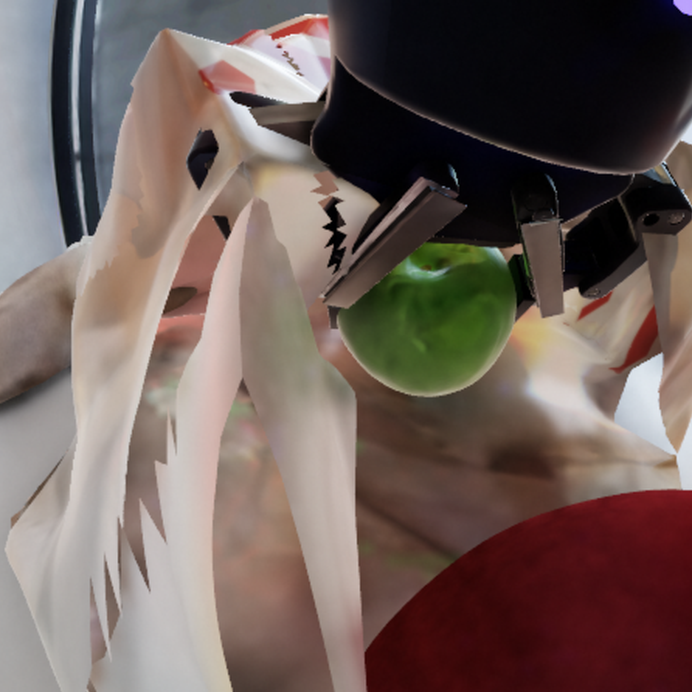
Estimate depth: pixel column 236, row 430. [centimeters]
13.5
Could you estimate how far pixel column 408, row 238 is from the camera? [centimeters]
8.3
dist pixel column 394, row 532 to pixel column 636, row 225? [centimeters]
11.9
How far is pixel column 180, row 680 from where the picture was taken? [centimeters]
1.2
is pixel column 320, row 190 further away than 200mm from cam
yes
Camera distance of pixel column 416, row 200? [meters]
0.073
